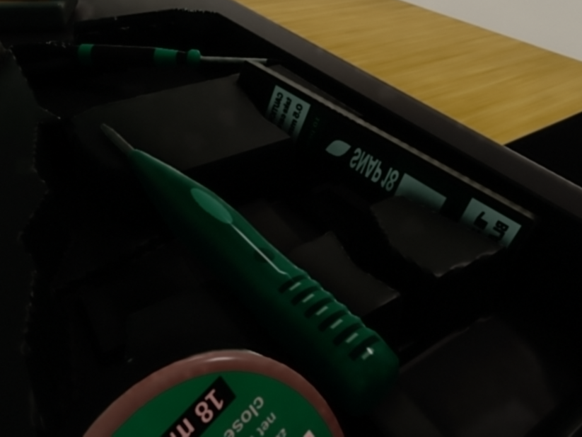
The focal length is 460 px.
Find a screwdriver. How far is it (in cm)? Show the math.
Pixel: (138, 53)
Edge pixels: (65, 53), (286, 62)
Size in the image = sqrt((286 - 65)**2 + (62 - 53)**2) = 221 px
Physical size ~ 12.0 cm
Distance = focal length * physical size / size in the image = 460 * 12.0 / 221 = 25.0 cm
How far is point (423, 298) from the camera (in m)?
0.123
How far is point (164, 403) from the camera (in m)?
0.070
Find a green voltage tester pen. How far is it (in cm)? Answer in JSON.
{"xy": [345, 353], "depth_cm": 8.7}
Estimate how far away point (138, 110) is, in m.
0.185
